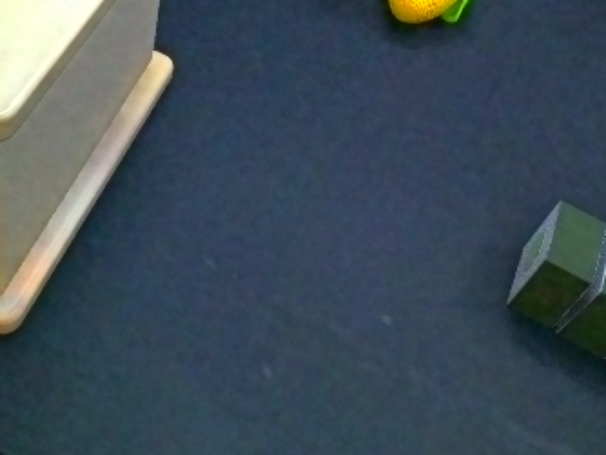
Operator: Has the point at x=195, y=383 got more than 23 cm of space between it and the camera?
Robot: yes
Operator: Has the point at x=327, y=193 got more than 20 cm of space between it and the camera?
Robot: yes
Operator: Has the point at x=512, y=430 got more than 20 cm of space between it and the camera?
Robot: yes
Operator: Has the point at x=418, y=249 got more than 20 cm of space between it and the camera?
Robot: yes
